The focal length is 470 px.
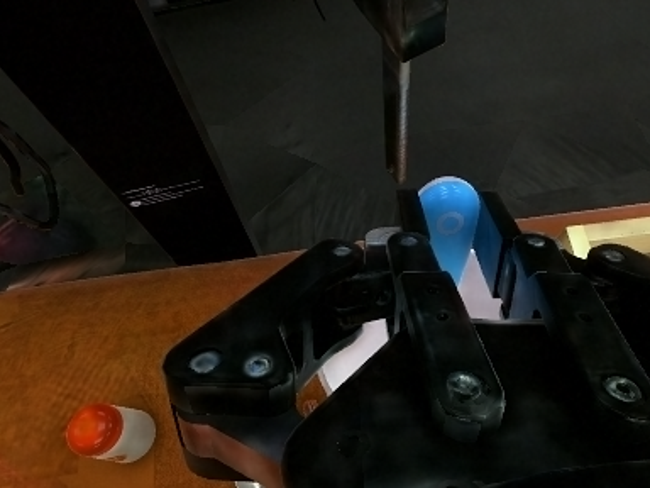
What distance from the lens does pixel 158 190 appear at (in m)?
0.391

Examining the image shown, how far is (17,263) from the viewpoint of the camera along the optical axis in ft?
2.979

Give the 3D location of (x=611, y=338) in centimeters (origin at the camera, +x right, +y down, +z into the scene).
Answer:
(5.3, 1.7, 8.1)

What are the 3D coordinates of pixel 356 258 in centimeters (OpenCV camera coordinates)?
(0.8, 0.4, 11.8)

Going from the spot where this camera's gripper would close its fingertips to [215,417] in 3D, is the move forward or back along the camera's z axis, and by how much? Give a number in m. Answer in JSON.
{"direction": "back", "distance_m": 0.081}

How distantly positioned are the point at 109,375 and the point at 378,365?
32.6 cm

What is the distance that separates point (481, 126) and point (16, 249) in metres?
0.943

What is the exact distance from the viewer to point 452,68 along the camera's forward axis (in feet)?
3.437

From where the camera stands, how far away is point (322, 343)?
12.4cm

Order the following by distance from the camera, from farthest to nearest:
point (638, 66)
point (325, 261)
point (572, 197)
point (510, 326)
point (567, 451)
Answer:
point (638, 66) > point (572, 197) > point (325, 261) > point (510, 326) > point (567, 451)

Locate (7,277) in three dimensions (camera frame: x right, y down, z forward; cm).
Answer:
(-56.8, 5.9, 89.7)

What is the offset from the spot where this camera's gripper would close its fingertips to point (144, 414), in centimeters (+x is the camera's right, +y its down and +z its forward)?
(-16.5, 12.5, 16.2)

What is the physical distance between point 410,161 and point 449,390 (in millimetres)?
907

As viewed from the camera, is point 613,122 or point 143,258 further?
point 613,122

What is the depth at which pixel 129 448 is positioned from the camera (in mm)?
303

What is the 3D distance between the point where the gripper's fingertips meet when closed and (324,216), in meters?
0.739

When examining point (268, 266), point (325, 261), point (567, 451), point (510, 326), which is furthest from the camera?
point (268, 266)

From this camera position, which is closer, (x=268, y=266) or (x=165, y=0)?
(x=268, y=266)

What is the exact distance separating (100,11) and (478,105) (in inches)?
34.98

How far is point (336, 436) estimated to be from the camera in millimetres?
74

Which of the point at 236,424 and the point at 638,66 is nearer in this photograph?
the point at 236,424

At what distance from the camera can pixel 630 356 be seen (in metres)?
0.077

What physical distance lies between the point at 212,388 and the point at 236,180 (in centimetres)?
89.9

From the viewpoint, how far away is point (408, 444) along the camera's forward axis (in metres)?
0.072

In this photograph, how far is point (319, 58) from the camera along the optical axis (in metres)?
1.087

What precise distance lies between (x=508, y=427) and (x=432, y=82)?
1060mm

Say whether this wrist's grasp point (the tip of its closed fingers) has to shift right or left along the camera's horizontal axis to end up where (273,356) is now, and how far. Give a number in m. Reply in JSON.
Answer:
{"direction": "left", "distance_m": 0.053}
